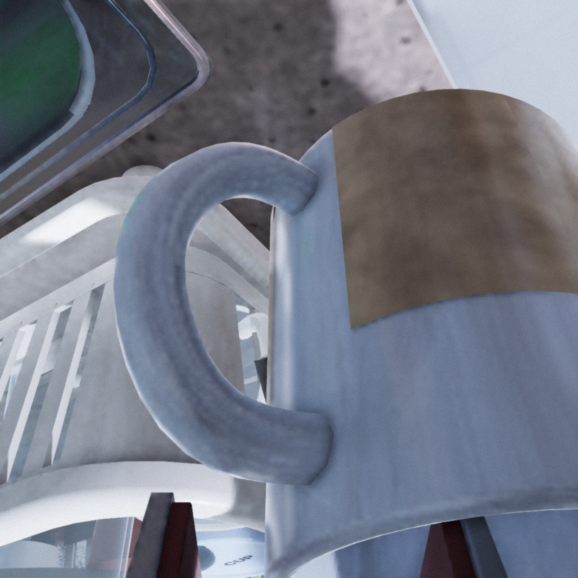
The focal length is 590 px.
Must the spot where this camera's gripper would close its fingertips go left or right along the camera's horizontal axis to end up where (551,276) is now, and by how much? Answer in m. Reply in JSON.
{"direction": "right", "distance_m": 0.036}

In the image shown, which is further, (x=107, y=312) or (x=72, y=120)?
(x=72, y=120)

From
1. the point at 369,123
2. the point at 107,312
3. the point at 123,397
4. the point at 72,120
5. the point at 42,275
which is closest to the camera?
the point at 369,123

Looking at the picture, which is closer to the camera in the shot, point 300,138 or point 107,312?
point 107,312

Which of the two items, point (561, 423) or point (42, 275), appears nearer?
point (561, 423)

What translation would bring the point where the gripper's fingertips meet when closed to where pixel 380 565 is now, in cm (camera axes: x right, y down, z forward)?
(1.6, 1.7, 3.0)

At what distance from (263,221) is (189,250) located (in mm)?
66

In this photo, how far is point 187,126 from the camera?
9.88 inches

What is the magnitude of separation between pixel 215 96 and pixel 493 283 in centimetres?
18.2

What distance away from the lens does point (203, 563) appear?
313mm

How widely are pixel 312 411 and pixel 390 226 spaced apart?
0.034 meters

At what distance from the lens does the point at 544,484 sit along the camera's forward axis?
68mm

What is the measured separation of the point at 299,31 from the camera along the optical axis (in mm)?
221

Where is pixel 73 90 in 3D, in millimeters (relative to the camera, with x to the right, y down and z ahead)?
(-89, -82, 244)

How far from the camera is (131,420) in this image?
184mm

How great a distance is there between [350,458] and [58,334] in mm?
232

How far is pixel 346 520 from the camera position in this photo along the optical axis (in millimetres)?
76

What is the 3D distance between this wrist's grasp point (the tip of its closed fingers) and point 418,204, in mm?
61

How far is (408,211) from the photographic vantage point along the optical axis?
0.102 metres

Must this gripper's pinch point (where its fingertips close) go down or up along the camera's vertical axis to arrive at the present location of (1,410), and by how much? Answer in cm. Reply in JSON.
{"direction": "down", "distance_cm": 2.4}

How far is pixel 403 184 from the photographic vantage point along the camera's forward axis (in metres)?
0.107

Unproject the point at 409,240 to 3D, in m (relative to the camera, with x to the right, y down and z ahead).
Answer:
(0.020, -0.008, 0.098)

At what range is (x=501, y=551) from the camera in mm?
132

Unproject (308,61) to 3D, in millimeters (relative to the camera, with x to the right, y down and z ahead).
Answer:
(8, -89, 231)

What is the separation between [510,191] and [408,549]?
83 millimetres

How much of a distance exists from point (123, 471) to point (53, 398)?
6.0 centimetres

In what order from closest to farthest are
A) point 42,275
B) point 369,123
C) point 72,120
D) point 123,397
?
1. point 369,123
2. point 123,397
3. point 72,120
4. point 42,275
